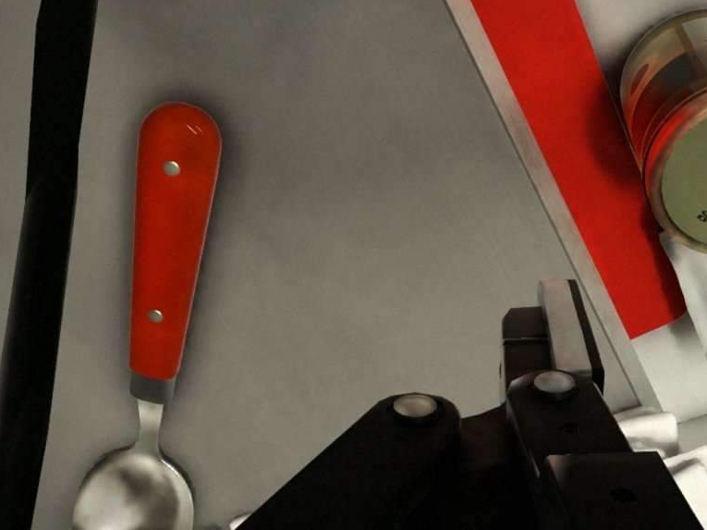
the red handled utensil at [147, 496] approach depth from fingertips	120 mm
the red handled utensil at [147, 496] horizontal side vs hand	Left
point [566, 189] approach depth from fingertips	284 mm
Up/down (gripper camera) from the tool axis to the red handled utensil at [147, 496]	Down
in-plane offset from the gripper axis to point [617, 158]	Right 41 mm; down 44 mm
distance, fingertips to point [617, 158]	286 mm
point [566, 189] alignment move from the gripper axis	Right 18 mm; down 60 mm
